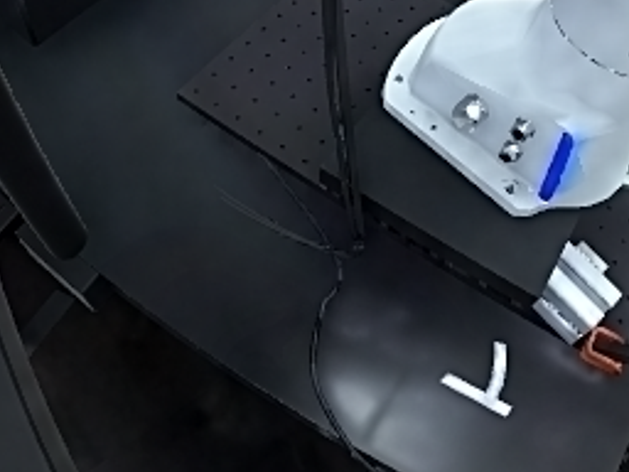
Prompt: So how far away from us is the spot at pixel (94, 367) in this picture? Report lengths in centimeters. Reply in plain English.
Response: 121.9 cm.

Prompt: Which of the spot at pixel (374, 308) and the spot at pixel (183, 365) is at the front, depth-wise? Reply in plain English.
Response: Closer: the spot at pixel (374, 308)

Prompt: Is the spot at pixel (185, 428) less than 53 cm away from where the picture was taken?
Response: Nope.

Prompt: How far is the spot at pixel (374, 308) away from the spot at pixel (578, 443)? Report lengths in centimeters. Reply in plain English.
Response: 19.8 cm or so.

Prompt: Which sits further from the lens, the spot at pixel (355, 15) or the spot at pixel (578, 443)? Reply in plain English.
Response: the spot at pixel (355, 15)

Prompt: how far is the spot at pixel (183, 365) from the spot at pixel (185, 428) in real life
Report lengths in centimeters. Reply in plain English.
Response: Roughly 12.8 cm in a straight line.

